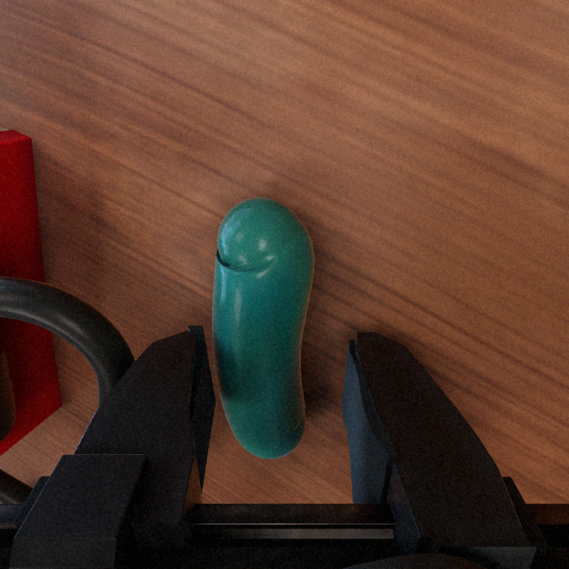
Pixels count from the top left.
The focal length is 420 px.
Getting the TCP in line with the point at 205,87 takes 1.5 cm left and 6.0 cm up.
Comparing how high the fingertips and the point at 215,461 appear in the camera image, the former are higher.
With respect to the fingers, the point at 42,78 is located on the left.
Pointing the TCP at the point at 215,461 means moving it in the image down.
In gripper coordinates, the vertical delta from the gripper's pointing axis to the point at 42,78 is 6.1 cm up.
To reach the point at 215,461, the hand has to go left.
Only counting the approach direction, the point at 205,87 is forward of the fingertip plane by 1.9 cm.
